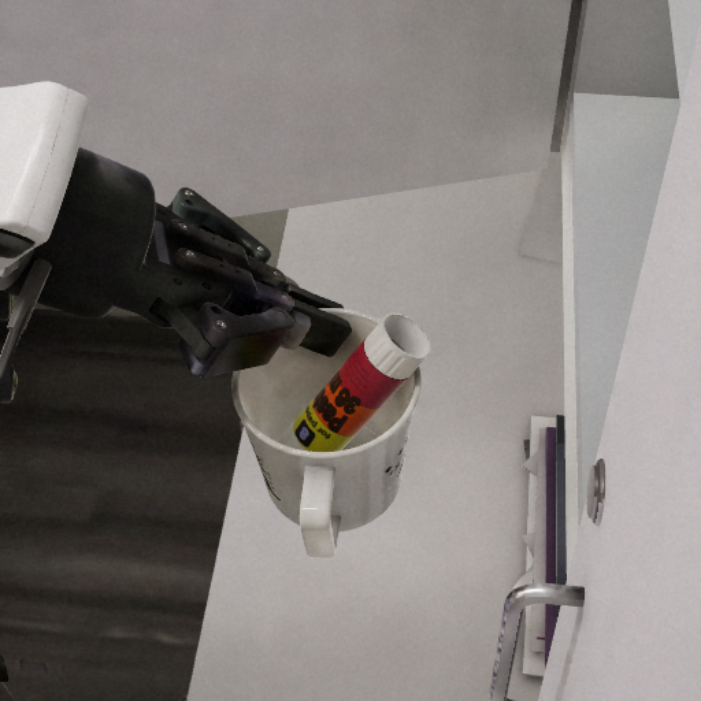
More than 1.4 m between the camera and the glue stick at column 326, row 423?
no
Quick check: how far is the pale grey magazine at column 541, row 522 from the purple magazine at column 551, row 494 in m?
Straight line: 0.03 m.
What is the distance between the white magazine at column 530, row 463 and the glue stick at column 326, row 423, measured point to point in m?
~0.71 m
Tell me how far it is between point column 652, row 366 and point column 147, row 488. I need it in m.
approx 2.07 m
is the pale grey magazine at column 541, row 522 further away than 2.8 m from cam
no
